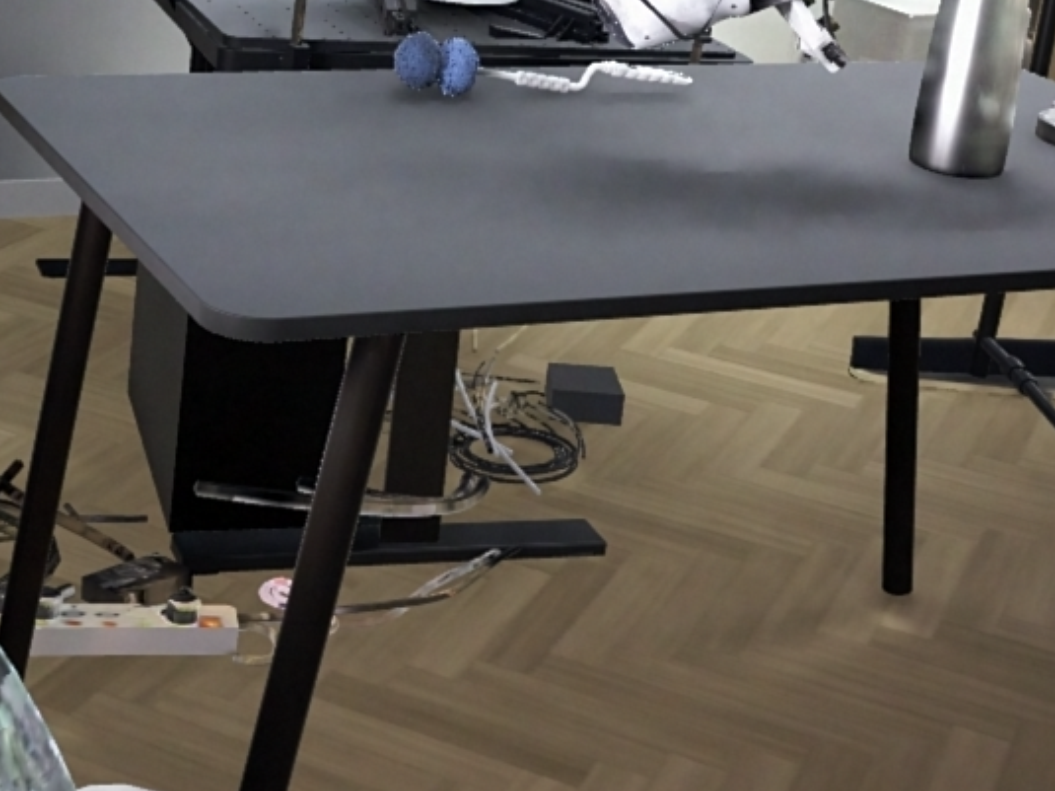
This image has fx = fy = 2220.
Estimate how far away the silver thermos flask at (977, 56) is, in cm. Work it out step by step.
Actual span: about 8.8 cm
Opposite edges: (928, 47), (1021, 64)
Apparent span = sqrt((1021 - 928)^2 + (64 - 47)^2) = 95 px
Distance from the camera = focal length * actual span / apparent span = 2220 * 8.8 / 95 = 205.6 cm
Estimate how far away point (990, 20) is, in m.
2.15
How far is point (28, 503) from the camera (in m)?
2.35
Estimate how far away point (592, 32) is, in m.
2.60
